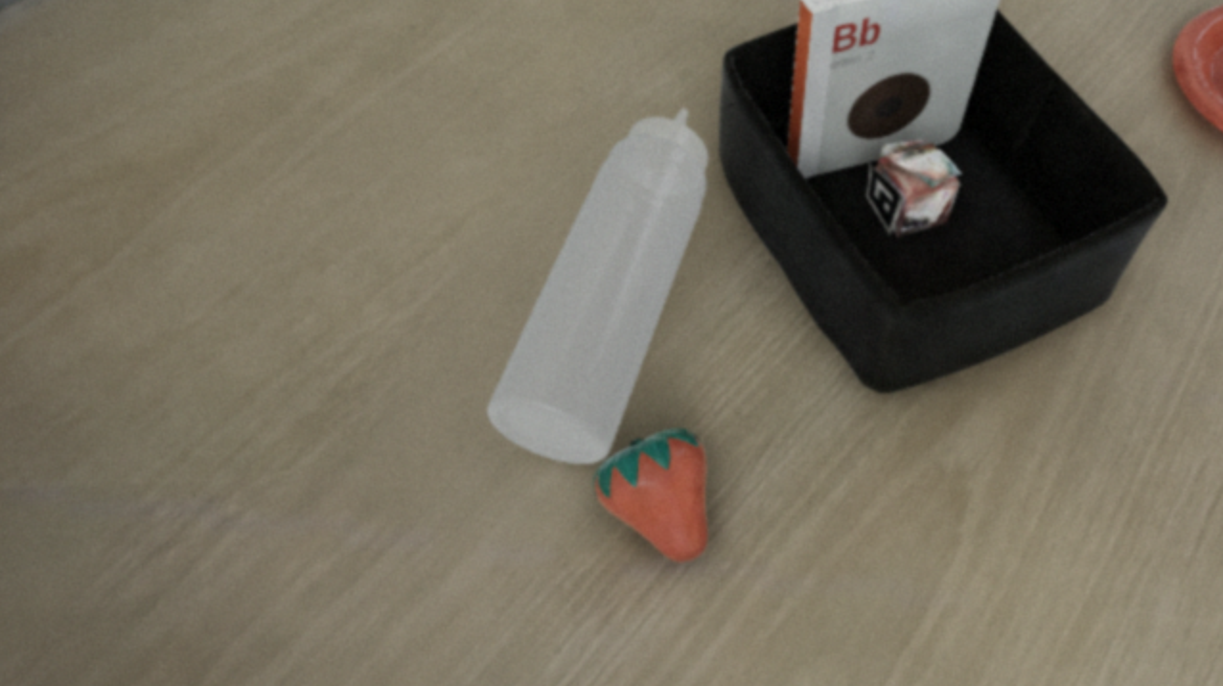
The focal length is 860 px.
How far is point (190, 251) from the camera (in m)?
0.417
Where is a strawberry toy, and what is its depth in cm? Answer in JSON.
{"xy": [645, 489], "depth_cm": 31.2}
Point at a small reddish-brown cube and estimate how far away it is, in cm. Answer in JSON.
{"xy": [894, 188], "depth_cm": 38.5}
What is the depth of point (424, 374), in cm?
38.2
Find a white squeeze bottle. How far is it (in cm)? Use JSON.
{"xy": [600, 320], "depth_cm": 33.9}
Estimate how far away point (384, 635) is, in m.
0.324
